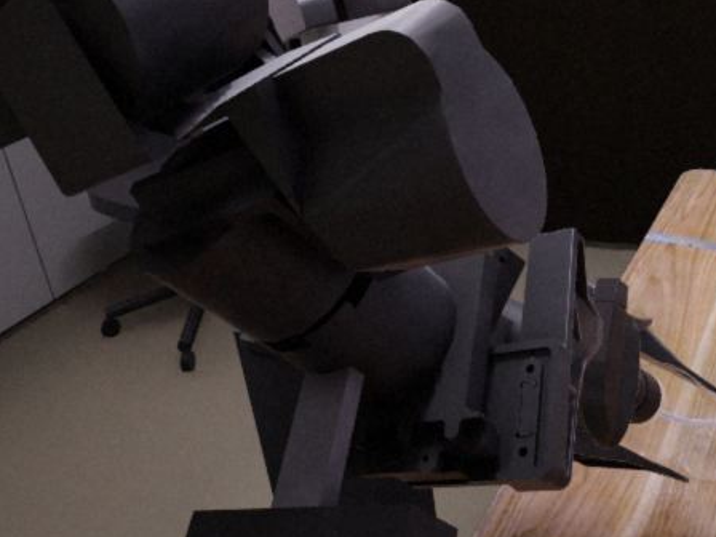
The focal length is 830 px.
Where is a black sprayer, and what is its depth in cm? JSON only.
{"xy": [635, 392], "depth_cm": 46.8}
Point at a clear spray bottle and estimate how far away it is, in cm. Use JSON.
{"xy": [697, 425], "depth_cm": 50.2}
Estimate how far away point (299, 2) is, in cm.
60.6
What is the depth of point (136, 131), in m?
0.218
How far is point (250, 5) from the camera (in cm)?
25.8
